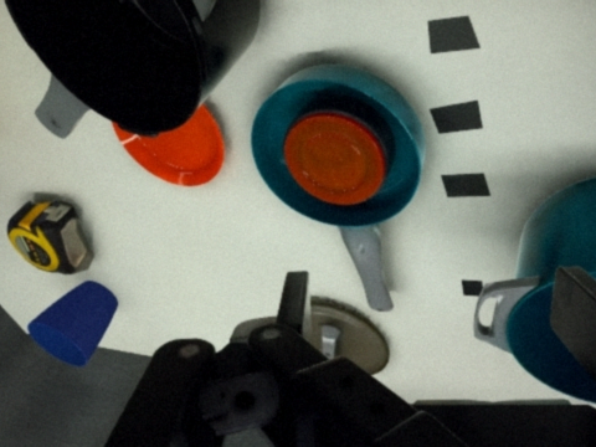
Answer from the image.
**Question:** What's the camera depth reading for the blue cup near column 85, row 311?
**Answer:** ~572 mm.

**Question:** Report the depth value at the shallow teal pan near column 365, row 255.
**Answer:** ~372 mm.

**Question:** Between the orange topped disc near column 348, row 152 and point column 594, row 32, which is nearer the lens?
**Answer:** Point column 594, row 32.

**Question:** How far away does point column 152, row 189 sit from the point where this was shot?
**Answer:** ~452 mm.

**Question:** Give an estimate of the distance between the shallow teal pan near column 365, row 255 and the blue cup near column 85, row 311.
**Answer:** ~363 mm.

**Question:** Tell me the depth offset from point column 114, row 70 to the tape measure near column 45, row 236.
**Answer:** ~178 mm.

**Question:** Depth of point column 157, row 215 from the viewer?
**Answer:** ~475 mm.

**Question:** How much further from the camera does point column 99, row 128 appear to be than point column 515, row 220?
**Answer:** ~96 mm.

